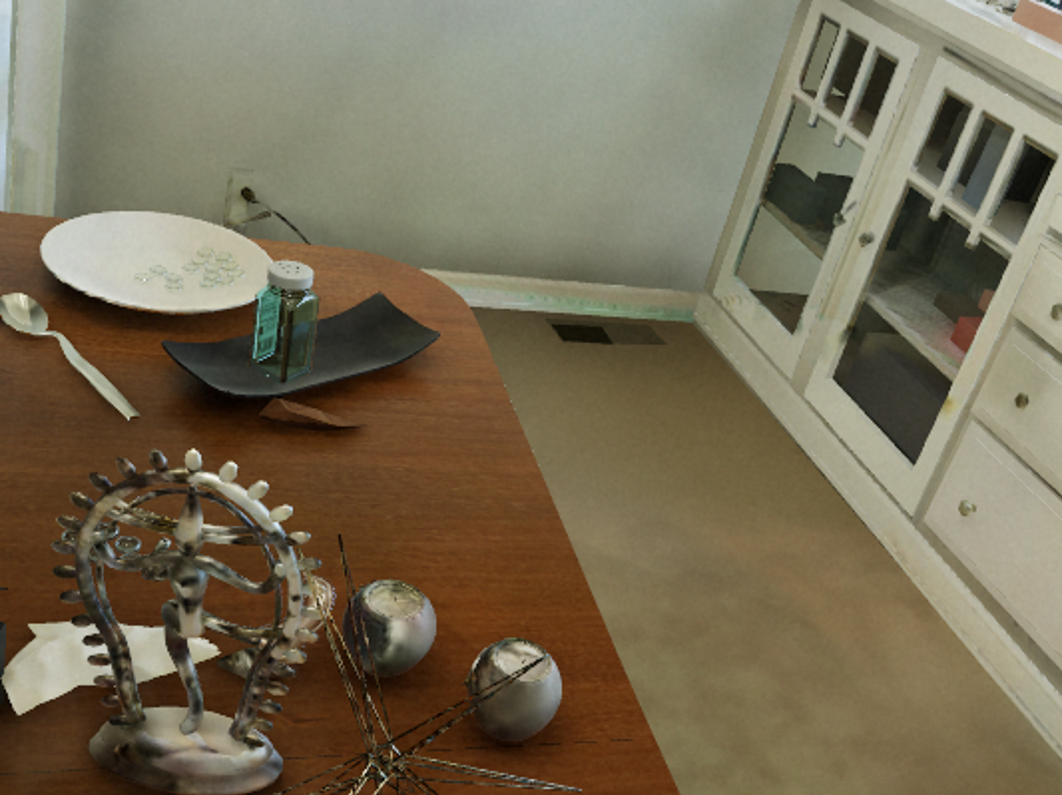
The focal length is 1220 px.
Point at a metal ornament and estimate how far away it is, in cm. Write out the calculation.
Pixel: (162, 746)
Opposite edges: (70, 622), (300, 622)
Size in the image = 300 - 70 = 230 px
Actual size ≈ 13.1 cm
Distance = focal length · actual size / size in the image = 1220 · 13.1 / 230 = 69.5 cm
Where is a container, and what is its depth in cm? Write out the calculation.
Pixel: (271, 333)
Opposite edges: (278, 382), (288, 289)
Size in the image = √((288 - 278)² + (382 - 289)²) = 94 px
Actual size ≈ 8.8 cm
Distance = focal length · actual size / size in the image = 1220 · 8.8 / 94 = 114.2 cm
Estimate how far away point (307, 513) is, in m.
0.98
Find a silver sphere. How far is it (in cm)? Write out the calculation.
Pixel: (395, 594)
Opposite edges: (369, 599), (420, 599)
Size in the image = 420 - 369 = 51 px
Actual size ≈ 3.5 cm
Distance = focal length · actual size / size in the image = 1220 · 3.5 / 51 = 83.7 cm
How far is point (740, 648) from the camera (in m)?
2.29
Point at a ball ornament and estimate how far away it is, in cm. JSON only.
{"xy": [503, 724], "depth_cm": 79.8}
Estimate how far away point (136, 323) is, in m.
1.15
